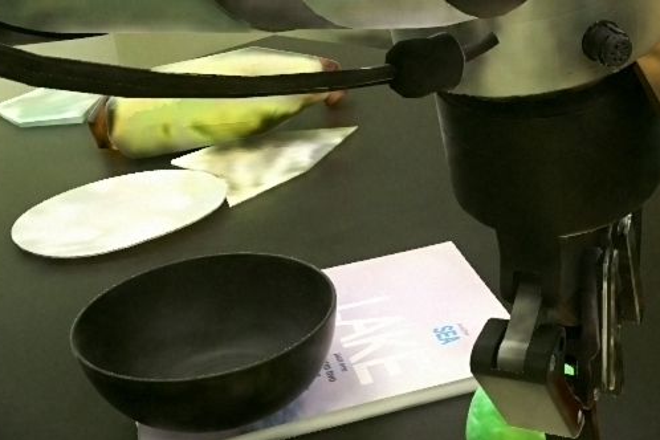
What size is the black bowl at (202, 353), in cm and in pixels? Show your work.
Physical span ≈ 15.5 cm
Edges: (78, 362), (335, 326)
Span in the image = √((335 − 78)² + (362 − 326)²) = 260 px
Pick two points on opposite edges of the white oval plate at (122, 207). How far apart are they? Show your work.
Physical span ≈ 21.2 cm
Edges: (14, 242), (223, 182)
Span in the image = √((223 − 14)² + (242 − 182)²) = 217 px
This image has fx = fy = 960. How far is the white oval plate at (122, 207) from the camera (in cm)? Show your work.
Distance from the camera = focal length × physical span ÷ span in the image = 960 × 21.2 ÷ 217 = 93.8 cm
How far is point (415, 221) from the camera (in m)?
0.93
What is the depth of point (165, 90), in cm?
21.6
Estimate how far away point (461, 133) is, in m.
0.30
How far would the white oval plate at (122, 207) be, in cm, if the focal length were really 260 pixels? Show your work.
Distance from the camera = focal length × physical span ÷ span in the image = 260 × 21.2 ÷ 217 = 25.4 cm
